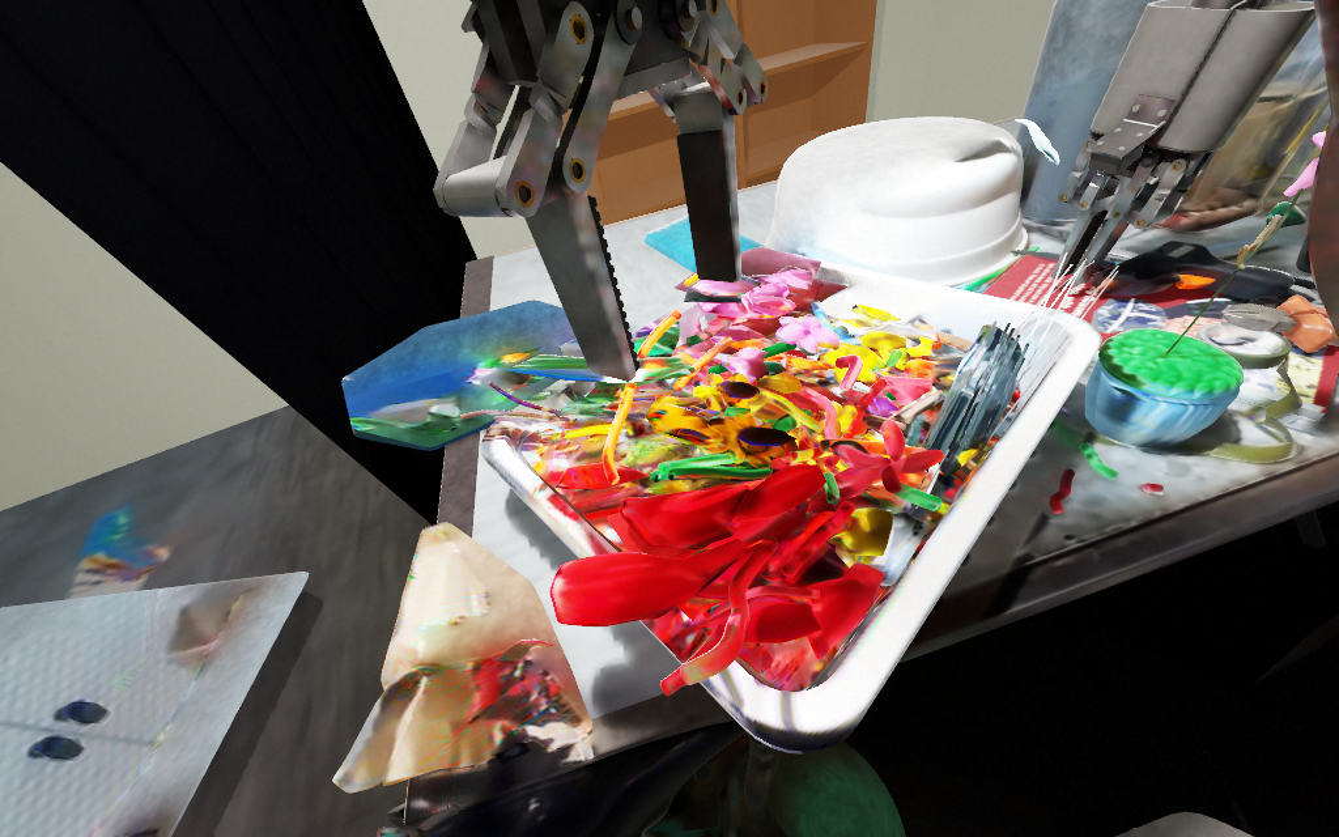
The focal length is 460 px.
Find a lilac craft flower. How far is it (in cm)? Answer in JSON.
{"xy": [813, 338], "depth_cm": 30.5}
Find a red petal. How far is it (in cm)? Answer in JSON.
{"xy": [791, 480], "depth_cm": 24.2}
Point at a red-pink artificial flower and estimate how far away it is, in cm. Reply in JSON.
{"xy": [847, 480], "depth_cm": 24.8}
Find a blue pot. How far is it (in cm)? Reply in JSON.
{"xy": [1173, 411], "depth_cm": 30.5}
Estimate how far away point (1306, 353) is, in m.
0.365
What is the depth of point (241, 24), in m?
0.616
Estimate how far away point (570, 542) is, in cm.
27.0
